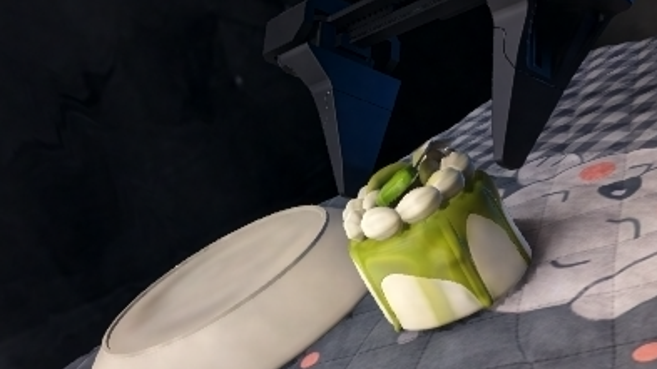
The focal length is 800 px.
<question>Tell which is farther away: the plate at 286,276 or the green cake at 432,256.</question>
<answer>the plate</answer>
<question>Tell which is farther away: pixel 306,269 or pixel 475,112.</question>
<answer>pixel 475,112</answer>
<question>Tell which is farther away: pixel 535,291 or pixel 276,323.</question>
<answer>pixel 276,323</answer>
